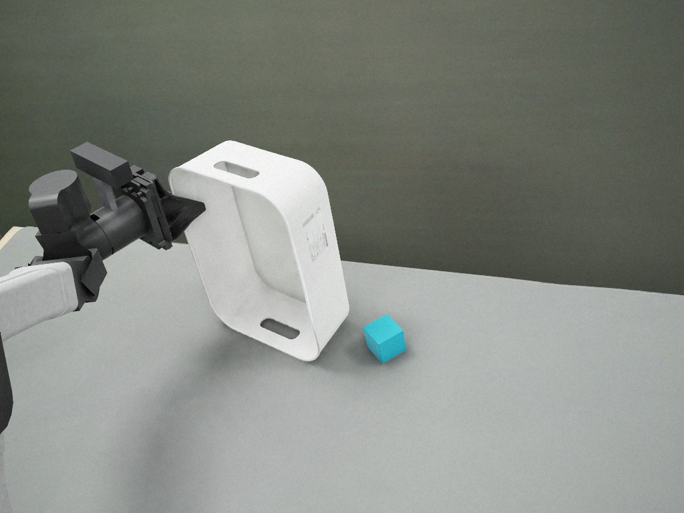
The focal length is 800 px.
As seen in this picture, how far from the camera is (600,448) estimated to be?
36.48 inches

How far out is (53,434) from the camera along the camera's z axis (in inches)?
43.02

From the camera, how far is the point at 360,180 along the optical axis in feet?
6.541

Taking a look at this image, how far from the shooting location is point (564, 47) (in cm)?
160.4

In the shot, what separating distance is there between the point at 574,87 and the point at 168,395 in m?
1.055

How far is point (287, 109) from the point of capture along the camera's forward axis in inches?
75.22

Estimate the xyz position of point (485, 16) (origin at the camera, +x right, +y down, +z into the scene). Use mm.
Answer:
(288, -482, 1608)

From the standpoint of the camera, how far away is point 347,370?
108.4cm

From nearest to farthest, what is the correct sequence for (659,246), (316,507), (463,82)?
1. (316,507)
2. (463,82)
3. (659,246)

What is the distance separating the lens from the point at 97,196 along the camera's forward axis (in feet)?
7.625

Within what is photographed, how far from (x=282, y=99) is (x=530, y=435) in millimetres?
1163

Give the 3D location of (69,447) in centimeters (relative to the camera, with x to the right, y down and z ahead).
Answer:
(-36.5, 25.5, 107.1)

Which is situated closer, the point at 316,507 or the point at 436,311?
the point at 316,507

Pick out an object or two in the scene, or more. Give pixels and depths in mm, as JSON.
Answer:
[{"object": "white box", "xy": [260, 196], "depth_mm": 1104}, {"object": "blue cube", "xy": [381, 334], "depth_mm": 1066}]

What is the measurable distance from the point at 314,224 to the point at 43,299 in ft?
1.090

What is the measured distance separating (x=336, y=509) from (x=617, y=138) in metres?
1.122

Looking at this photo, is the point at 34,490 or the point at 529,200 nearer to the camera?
the point at 34,490

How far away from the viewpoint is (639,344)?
1.028 meters
